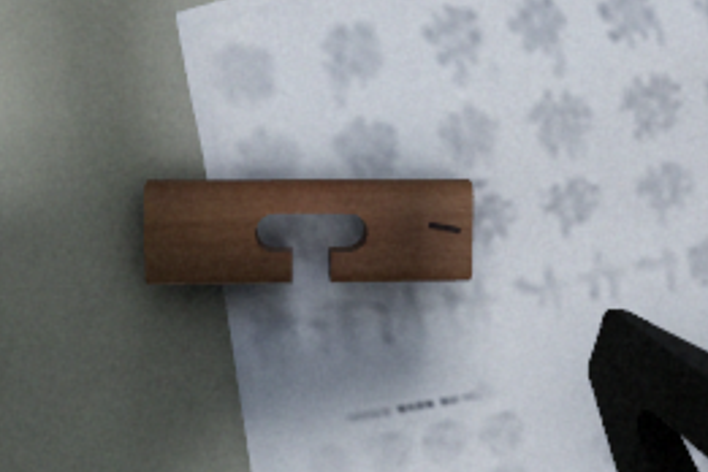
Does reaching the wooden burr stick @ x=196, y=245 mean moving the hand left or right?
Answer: Left.
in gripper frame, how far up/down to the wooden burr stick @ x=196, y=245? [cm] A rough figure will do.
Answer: Down 2 centimeters.
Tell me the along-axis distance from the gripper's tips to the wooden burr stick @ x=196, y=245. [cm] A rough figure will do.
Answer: 6 centimeters.
